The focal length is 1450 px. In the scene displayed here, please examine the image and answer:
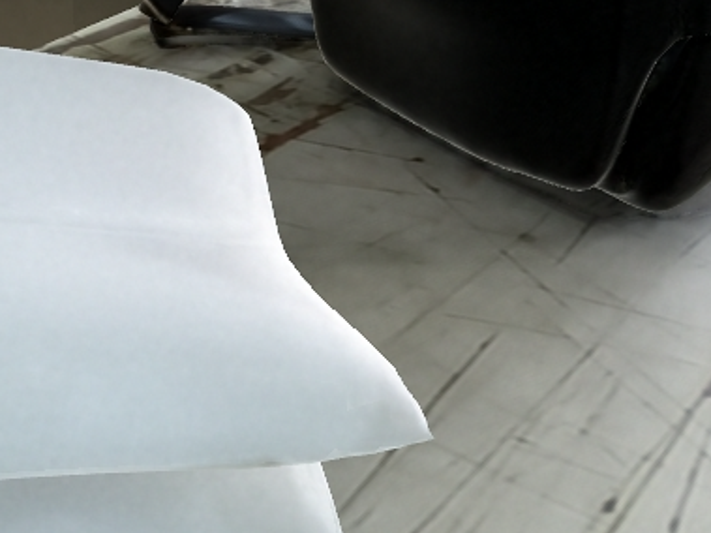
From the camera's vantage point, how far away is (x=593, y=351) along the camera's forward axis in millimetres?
518

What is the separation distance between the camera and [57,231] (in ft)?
1.04

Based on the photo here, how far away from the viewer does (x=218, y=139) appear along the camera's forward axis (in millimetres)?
395

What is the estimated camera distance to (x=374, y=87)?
64.5cm

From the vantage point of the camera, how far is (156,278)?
306mm

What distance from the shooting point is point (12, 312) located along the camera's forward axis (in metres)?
0.29

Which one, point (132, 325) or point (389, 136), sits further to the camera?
point (389, 136)

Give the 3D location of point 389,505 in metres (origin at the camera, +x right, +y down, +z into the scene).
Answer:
(0.010, 0.074, 0.443)

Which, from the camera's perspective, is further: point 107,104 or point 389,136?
point 389,136

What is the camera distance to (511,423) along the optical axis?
48.1cm

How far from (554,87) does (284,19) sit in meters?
0.20

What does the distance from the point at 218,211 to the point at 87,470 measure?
8.2 cm

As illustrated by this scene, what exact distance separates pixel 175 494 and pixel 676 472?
0.19 m

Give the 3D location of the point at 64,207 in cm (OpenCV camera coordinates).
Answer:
(-6.5, -1.3, 33.1)

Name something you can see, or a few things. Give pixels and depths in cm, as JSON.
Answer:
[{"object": "black leather backpack", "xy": [636, 15], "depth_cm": 53.6}]

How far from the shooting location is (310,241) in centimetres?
56.9

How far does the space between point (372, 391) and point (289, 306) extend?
0.086 feet

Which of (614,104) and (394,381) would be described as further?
(614,104)
